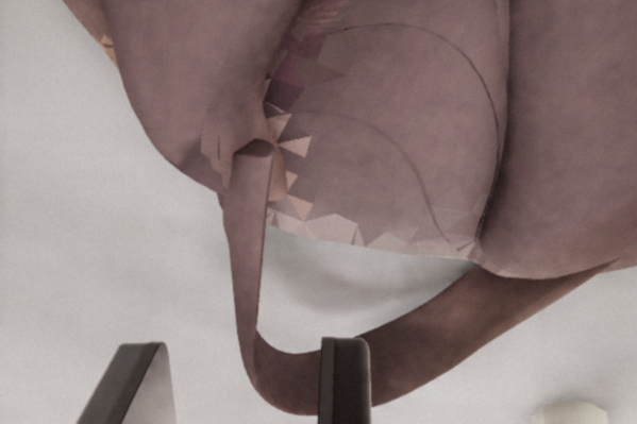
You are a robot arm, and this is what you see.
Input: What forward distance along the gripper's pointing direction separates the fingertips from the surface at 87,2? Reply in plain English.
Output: That'd be 0.012 m.
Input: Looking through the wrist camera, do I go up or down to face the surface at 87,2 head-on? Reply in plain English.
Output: It has to go up to point at the surface at 87,2.
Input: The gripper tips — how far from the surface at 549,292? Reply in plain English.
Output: Distance is 0.059 m.
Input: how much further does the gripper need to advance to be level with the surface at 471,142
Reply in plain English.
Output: About 0.014 m along the axis.
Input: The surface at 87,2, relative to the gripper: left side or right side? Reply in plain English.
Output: From what I can see, left.
